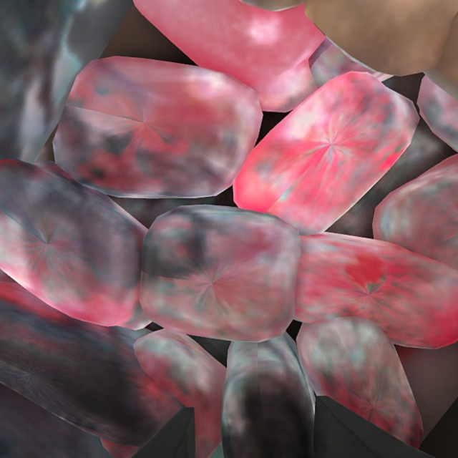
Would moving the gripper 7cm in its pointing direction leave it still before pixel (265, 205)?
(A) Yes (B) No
B
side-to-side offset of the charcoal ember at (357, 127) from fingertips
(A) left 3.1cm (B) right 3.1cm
B
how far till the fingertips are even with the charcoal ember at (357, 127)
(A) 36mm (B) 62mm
A
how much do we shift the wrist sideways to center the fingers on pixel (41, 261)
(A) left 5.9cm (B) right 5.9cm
A
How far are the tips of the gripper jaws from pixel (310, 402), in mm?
19mm
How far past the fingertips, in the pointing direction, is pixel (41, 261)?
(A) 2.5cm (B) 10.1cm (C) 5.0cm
A
